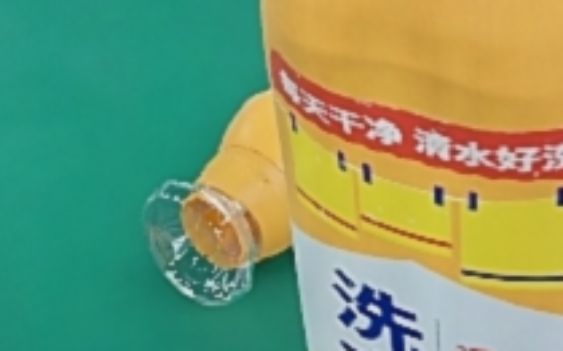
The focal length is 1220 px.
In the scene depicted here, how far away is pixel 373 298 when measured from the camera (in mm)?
265

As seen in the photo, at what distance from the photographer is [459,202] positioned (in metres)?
0.23

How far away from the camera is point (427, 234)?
0.791 feet

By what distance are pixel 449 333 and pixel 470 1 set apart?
88 mm

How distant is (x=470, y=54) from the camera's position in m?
0.20

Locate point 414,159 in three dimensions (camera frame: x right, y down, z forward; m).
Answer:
(0.024, -0.003, 0.229)

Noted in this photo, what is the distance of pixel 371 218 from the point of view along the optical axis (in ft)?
0.81

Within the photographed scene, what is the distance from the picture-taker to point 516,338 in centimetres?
25.5

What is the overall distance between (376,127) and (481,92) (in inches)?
1.03

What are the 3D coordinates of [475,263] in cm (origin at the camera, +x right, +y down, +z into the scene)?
(3.7, 1.7, 24.2)

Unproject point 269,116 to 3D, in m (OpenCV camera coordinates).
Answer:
(-0.006, -0.029, 0.595)

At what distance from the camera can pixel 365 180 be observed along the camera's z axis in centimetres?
24.0

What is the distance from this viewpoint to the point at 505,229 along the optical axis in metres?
0.23

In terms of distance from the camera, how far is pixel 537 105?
208 mm

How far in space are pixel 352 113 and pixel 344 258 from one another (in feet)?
0.15
